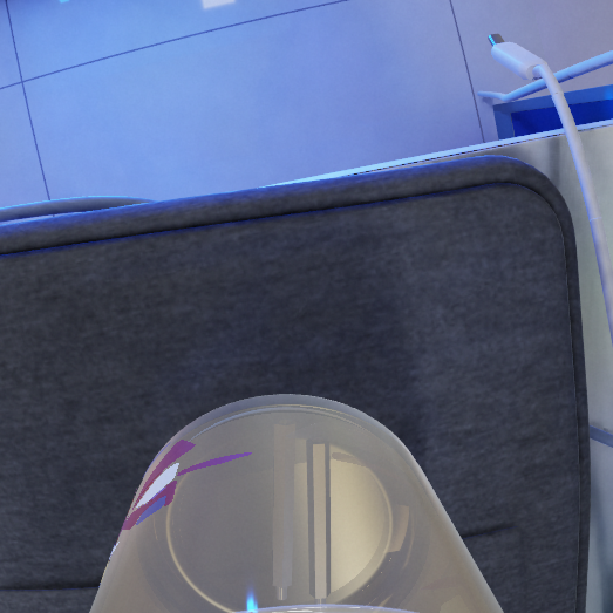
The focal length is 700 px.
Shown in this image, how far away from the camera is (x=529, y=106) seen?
2.541ft

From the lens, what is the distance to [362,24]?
86.4 centimetres

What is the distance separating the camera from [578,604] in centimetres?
19.1

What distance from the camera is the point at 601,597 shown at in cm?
21.6

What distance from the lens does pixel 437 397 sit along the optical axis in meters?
0.167

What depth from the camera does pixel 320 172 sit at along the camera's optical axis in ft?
2.968

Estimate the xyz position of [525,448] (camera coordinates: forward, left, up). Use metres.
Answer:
(0.173, -0.057, -0.038)

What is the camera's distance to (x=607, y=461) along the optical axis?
0.666 feet

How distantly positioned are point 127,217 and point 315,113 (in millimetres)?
769

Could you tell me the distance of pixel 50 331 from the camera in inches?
6.11

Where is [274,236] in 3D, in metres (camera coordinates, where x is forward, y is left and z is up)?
(0.155, 0.007, 0.016)

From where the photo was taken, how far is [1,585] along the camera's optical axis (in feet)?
0.581

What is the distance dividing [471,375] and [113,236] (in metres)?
0.092

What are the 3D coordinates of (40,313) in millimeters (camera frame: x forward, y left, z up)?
(154, 62, -3)
